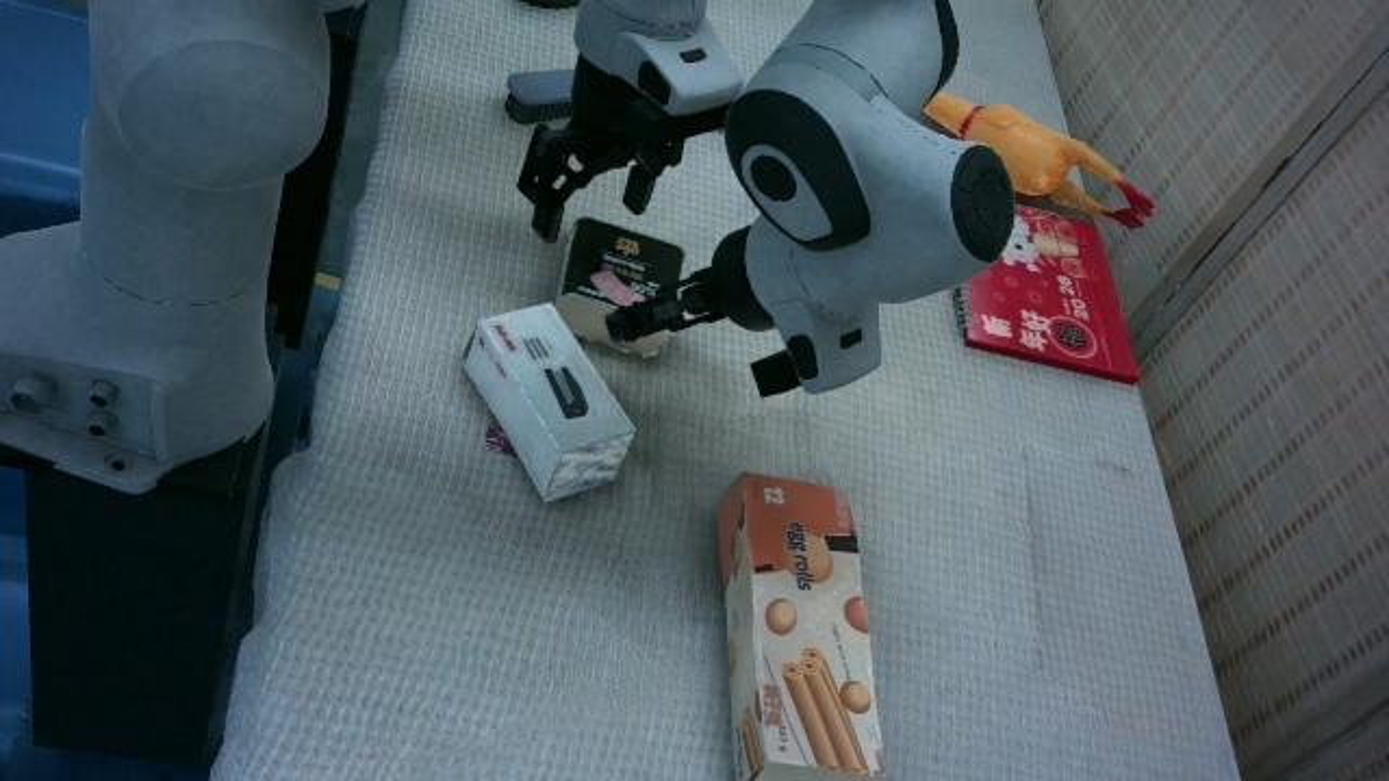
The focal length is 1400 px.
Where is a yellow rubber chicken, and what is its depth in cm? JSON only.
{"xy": [1025, 155], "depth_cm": 139.3}
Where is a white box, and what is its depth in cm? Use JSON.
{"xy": [580, 421], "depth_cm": 97.9}
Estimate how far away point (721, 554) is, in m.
1.02
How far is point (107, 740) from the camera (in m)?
1.20
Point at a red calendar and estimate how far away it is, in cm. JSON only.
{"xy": [1031, 287], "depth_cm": 133.0}
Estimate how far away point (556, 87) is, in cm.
125.3
